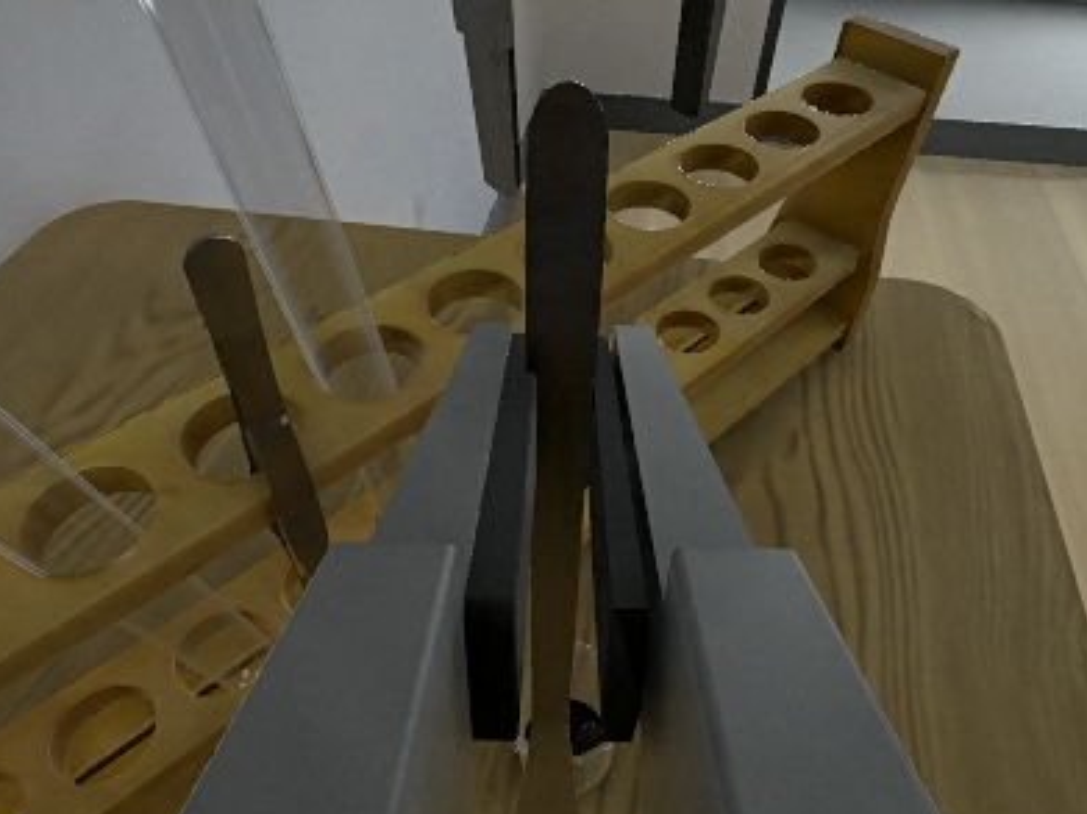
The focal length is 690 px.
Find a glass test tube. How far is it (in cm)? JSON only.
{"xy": [293, 190], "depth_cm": 13.6}
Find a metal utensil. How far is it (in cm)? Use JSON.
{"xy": [221, 301], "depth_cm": 12.0}
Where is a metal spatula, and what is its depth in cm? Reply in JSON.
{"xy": [562, 151], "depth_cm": 5.5}
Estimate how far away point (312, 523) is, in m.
0.166
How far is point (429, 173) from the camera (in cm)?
119.5
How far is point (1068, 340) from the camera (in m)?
1.498
